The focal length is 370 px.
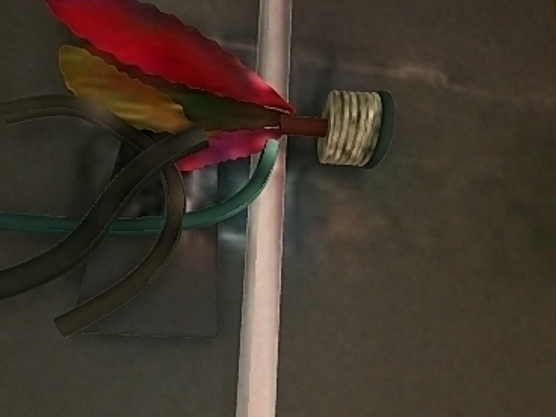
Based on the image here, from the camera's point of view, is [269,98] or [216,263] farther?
[269,98]

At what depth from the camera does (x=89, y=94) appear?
0.201 m

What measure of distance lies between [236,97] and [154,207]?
7.6cm

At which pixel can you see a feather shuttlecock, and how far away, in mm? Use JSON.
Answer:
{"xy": [216, 88], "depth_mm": 218}

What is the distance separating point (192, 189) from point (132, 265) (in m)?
0.053

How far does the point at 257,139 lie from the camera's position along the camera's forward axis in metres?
0.219

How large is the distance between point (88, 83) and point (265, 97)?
9.6 cm

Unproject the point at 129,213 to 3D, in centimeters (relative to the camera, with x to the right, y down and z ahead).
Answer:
(-8.0, 0.3, 19.1)

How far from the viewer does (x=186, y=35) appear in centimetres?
22.0

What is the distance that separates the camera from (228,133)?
0.218 m

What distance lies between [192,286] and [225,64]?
0.124 metres

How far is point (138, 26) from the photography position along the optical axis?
0.695 ft

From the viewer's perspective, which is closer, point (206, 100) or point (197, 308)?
point (197, 308)

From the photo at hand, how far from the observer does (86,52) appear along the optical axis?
8.17 inches

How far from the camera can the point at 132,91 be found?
0.208 m

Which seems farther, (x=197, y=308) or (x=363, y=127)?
(x=363, y=127)

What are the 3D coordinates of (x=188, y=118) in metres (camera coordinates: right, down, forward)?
(-0.052, -0.048, 0.213)

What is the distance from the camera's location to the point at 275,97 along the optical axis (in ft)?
0.749
